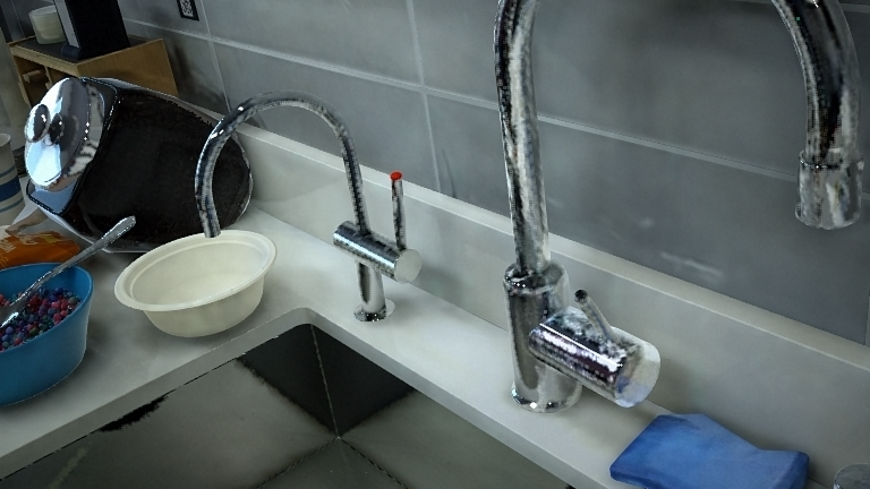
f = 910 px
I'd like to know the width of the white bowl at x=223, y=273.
5.3 in
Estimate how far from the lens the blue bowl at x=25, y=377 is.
30.9 in
